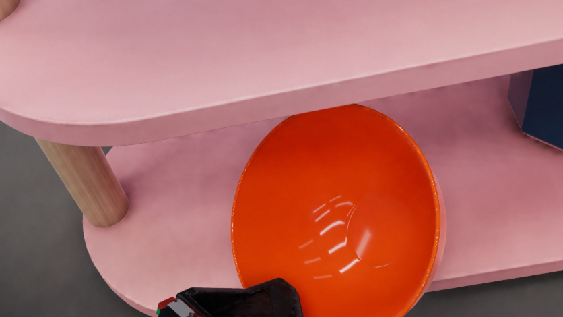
What is the distance between the camera and the spot at (525, 237)? Answer in centimetres.
=> approx. 37.1 cm
In terms of depth, which comes first from the camera: the spot at (98, 231) or the spot at (386, 44)?
=> the spot at (386, 44)
How far would I have to move to get from the spot at (98, 231) to the spot at (500, 295) in a straight line? Answer in centimetres.
=> approx. 25.4 cm
